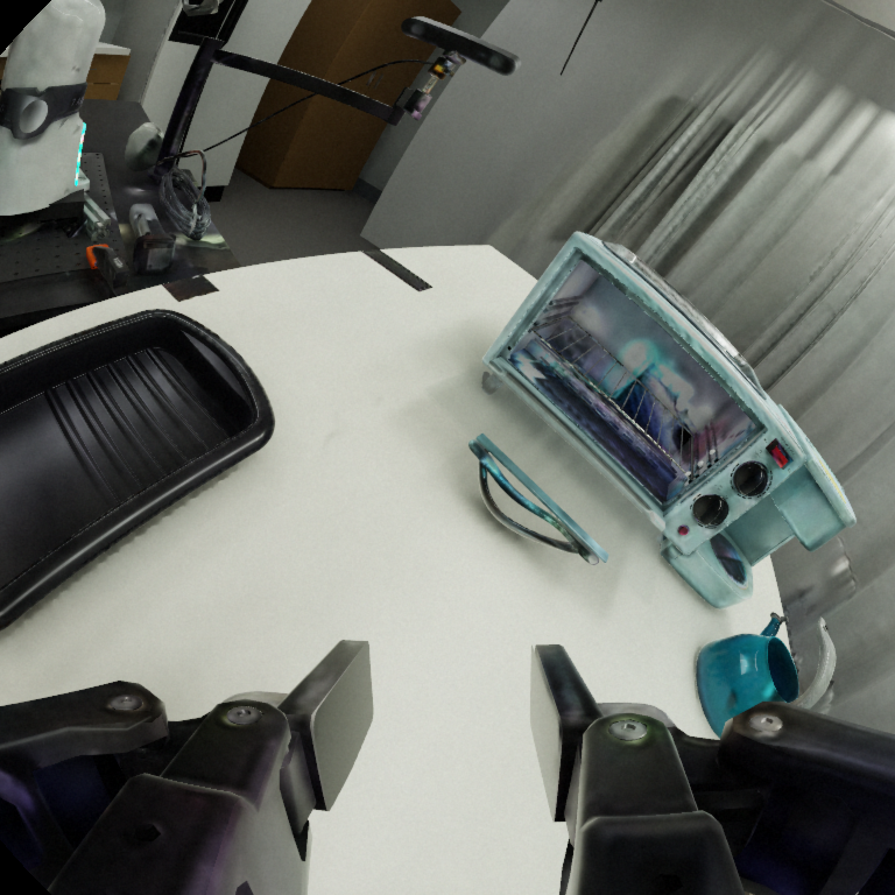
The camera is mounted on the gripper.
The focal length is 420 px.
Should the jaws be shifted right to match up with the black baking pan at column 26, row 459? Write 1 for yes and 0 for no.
0
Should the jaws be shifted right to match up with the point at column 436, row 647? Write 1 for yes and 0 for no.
0
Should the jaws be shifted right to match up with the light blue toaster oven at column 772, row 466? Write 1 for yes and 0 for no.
1
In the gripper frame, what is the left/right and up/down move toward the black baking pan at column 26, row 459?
left by 9.9 inches, up by 2.0 inches
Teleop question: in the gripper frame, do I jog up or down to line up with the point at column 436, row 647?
down
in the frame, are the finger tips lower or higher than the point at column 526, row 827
higher
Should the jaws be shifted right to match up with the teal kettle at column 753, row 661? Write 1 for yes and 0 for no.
1
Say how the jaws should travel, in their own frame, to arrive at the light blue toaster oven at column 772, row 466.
right by 11.7 inches, up by 2.3 inches, forward by 10.0 inches
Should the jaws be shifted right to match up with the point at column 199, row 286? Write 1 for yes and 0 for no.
0
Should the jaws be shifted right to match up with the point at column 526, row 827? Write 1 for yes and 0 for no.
1
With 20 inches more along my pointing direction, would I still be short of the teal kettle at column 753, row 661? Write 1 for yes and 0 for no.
0
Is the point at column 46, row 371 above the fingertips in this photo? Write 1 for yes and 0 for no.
1
